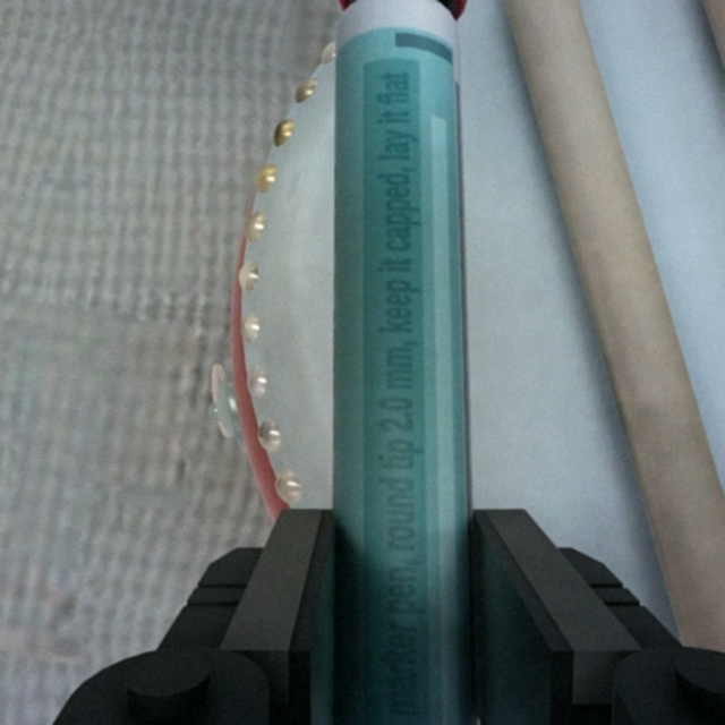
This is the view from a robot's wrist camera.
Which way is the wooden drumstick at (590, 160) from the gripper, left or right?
right
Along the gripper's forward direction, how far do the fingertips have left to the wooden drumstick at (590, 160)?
7.2 cm
